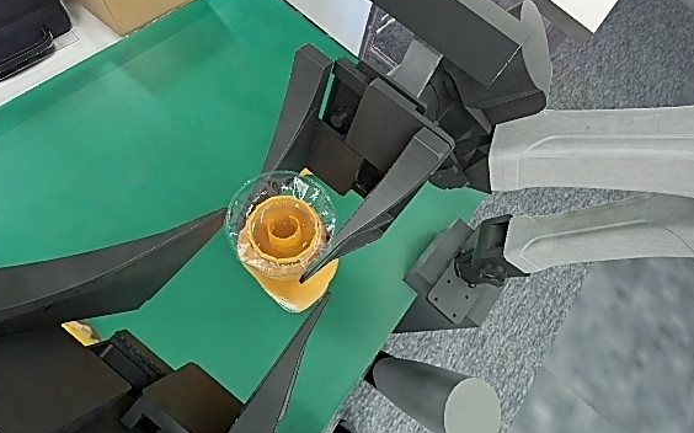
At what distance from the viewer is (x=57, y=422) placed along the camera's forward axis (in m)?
0.104

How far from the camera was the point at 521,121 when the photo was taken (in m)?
0.279

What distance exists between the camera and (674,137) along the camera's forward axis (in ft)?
0.728

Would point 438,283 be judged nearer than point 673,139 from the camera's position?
No

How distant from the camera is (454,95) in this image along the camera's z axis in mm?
252

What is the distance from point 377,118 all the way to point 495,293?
484 millimetres

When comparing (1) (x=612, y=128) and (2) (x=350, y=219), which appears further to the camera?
(1) (x=612, y=128)

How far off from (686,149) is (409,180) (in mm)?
197

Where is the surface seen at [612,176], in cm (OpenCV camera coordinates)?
(21.2, -3.1, 25.4)

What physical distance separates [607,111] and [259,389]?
310mm

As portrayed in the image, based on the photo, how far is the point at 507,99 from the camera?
0.234 m

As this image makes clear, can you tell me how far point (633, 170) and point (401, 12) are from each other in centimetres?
21.0

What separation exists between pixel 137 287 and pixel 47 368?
2.12 inches

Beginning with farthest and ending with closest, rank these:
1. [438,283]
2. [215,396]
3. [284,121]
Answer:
[438,283] > [284,121] > [215,396]

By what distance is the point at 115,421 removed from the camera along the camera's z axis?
0.138 metres

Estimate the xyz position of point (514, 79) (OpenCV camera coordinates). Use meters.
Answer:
(0.110, -0.088, 0.213)

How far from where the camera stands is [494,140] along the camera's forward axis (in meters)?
0.280

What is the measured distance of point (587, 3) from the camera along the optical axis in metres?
1.032

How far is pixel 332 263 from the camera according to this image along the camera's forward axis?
10.01 inches

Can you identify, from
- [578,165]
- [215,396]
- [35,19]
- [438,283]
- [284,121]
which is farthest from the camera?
[35,19]

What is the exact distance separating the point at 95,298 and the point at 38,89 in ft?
2.371

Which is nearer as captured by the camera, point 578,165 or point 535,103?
point 535,103

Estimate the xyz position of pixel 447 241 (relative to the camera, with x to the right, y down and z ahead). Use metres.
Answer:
(0.185, 0.047, 0.588)
